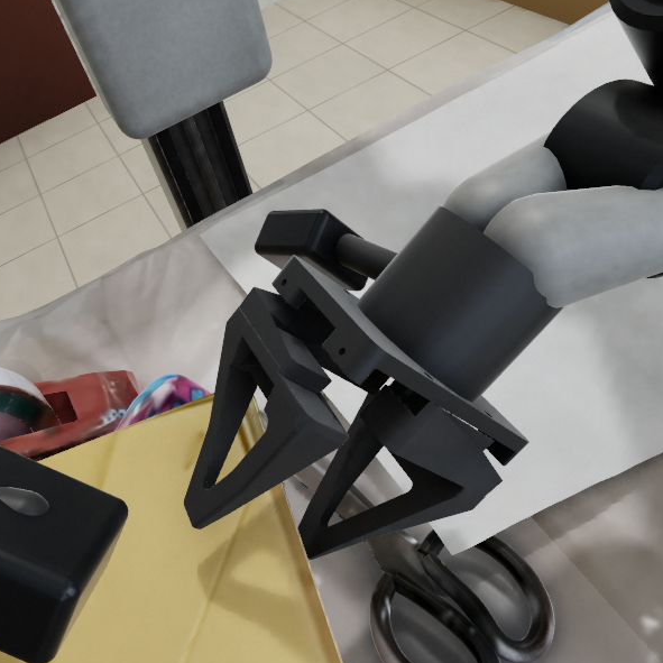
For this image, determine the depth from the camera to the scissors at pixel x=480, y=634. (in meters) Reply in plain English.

Roughly 0.309 metres from the viewpoint.

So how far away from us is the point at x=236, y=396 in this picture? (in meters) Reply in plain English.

0.242 metres.

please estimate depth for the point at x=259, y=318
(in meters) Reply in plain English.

The point at x=259, y=318 sits about 0.229 metres away.

